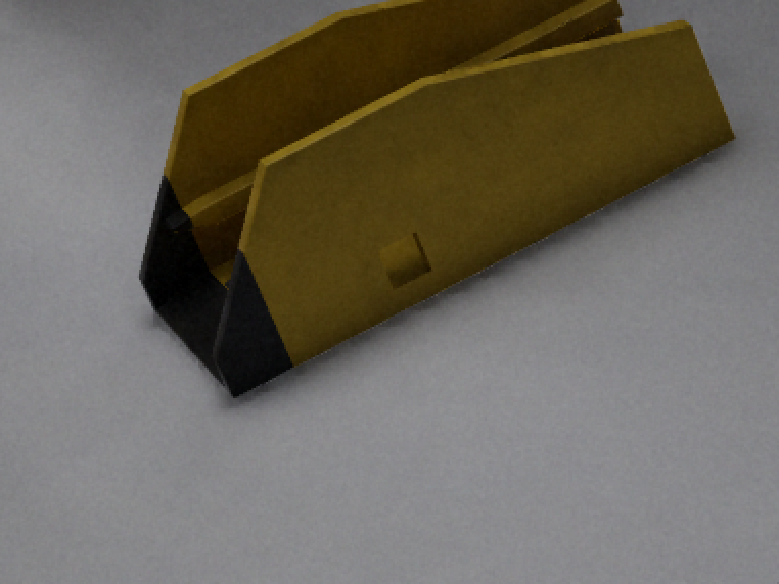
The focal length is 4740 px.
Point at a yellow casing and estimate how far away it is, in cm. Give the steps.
Position in the image: (324, 190)
Opposite edges: (141, 279), (622, 30)
Apparent size = √((622 - 141)² + (279 - 30)²) = 542 px
Real size ≈ 6.4 cm
Depth = focal length · real size / apparent size = 4740 · 6.4 / 542 = 56.0 cm
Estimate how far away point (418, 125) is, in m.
0.515
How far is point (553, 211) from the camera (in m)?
0.523
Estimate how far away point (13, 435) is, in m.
0.533
